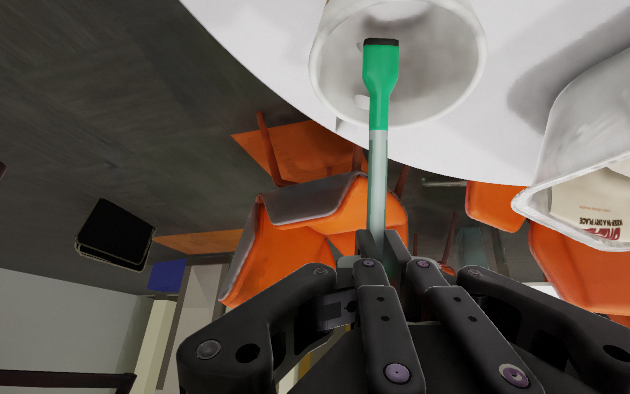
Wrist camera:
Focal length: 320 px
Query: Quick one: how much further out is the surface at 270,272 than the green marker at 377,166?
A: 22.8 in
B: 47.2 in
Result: B
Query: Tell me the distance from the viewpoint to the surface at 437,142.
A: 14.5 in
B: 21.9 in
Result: A
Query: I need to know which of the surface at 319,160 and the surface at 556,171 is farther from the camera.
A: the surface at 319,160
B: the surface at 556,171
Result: A
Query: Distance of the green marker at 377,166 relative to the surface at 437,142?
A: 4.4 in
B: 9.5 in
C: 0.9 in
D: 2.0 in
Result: B
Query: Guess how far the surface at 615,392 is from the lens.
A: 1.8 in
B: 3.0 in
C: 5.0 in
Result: B
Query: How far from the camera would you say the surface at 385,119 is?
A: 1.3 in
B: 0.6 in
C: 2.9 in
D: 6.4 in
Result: D
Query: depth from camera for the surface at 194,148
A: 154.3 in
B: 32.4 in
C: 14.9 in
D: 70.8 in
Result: D
